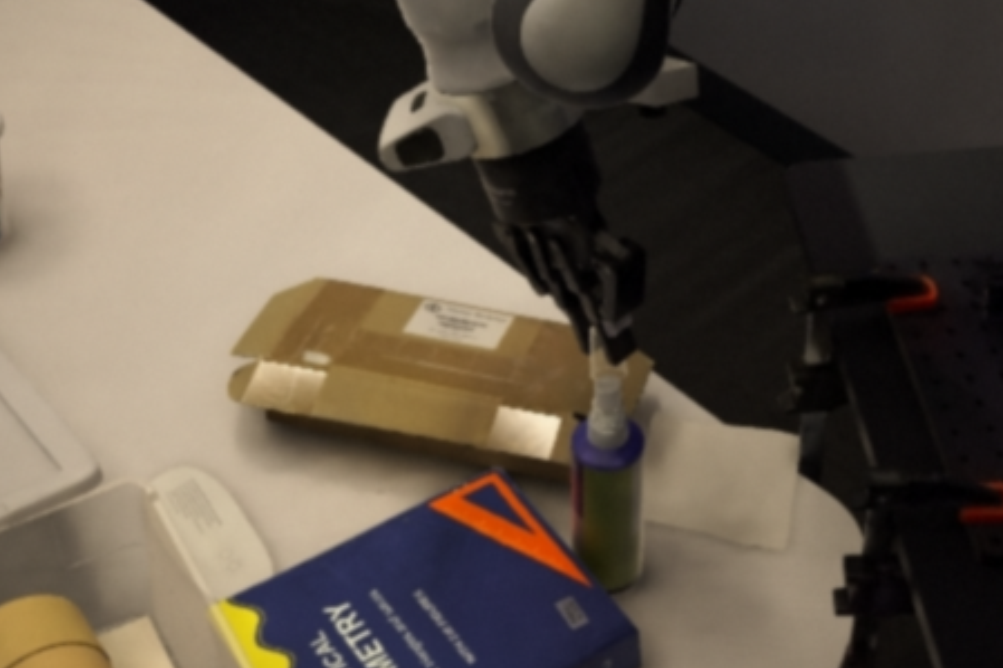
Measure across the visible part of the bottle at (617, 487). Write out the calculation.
Physical size ≈ 4.9 cm
Endpoints: (572, 487), (643, 487)
Apparent size = 643 − 572 = 71 px
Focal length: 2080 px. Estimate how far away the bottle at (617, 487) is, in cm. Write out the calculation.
Depth = focal length × physical size / apparent size = 2080 × 4.9 / 71 = 143.5 cm
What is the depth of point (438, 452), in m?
1.598
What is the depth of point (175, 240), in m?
1.783
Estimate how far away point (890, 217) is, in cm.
163.5
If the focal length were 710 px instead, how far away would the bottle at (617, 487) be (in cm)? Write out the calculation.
Depth = focal length × physical size / apparent size = 710 × 4.9 / 71 = 49.0 cm
